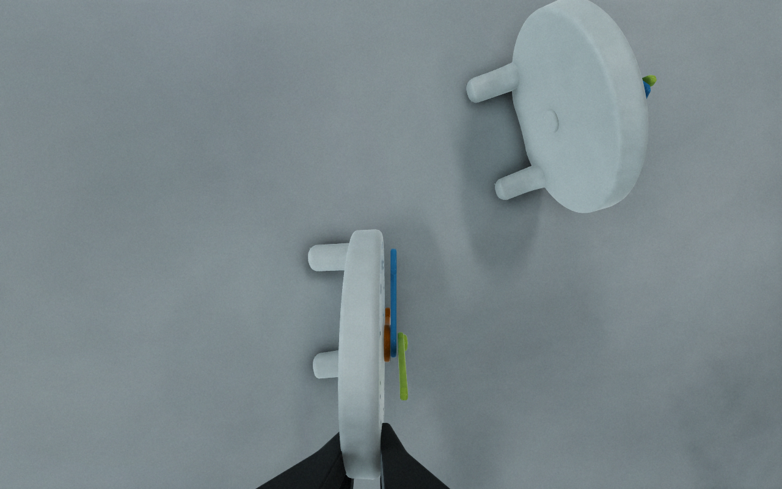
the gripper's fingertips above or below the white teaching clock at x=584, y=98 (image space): below
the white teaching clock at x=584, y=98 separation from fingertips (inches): 6.1
